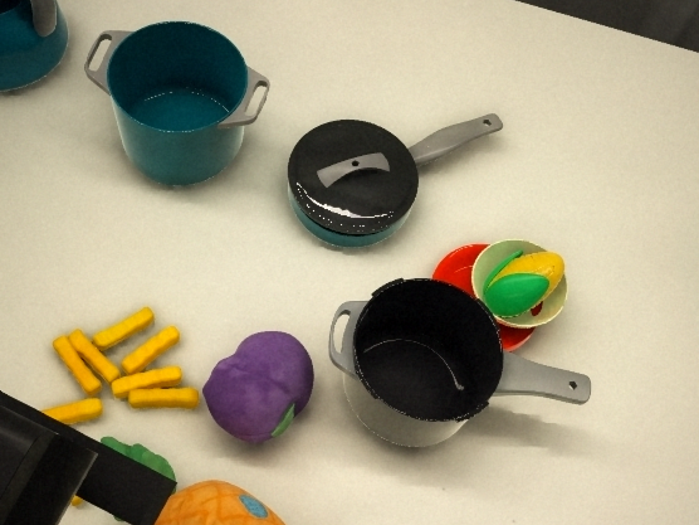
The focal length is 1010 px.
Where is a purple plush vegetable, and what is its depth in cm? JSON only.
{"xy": [277, 359], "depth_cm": 73.6}
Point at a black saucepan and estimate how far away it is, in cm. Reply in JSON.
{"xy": [411, 393], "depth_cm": 80.5}
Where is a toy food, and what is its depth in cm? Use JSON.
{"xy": [512, 286], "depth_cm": 80.5}
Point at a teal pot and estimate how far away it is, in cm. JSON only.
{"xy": [166, 120], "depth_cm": 89.0}
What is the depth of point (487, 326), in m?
0.763
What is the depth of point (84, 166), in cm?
85.9
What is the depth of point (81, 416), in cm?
74.9
